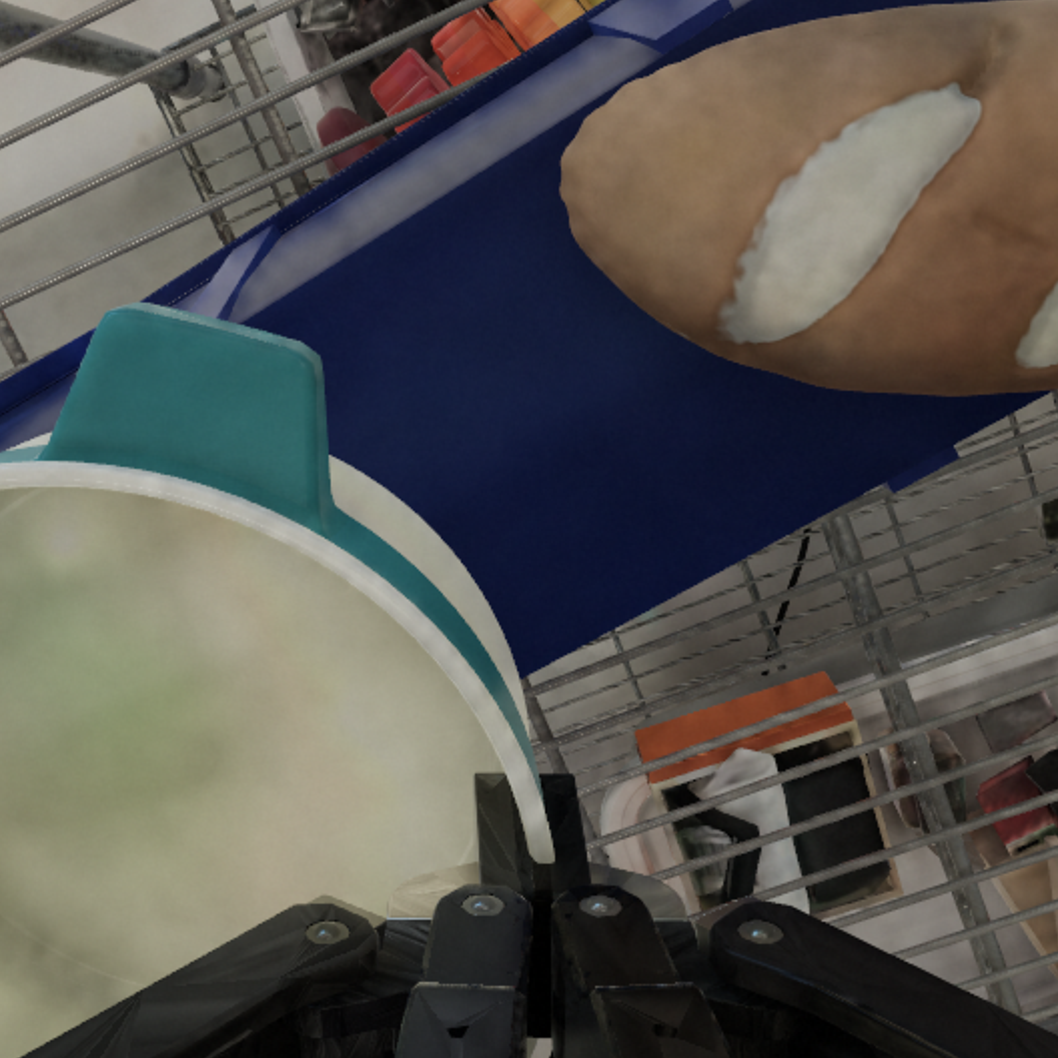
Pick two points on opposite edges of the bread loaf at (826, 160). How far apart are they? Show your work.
Actual size ≈ 5.9 cm
Opposite edges: (826, 18), (826, 388)
Size in pixels = 388 - 18 = 370 px
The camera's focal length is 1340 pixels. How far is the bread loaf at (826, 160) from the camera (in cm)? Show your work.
Distance = focal length × actual size / size in pixels = 1340 × 5.9 / 370 = 21.4 cm
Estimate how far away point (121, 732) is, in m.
0.236
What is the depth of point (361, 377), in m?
0.276
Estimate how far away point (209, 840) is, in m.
0.242
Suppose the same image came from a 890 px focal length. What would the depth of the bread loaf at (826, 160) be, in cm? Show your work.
Distance = focal length × actual size / size in pixels = 890 × 5.9 / 370 = 14.2 cm
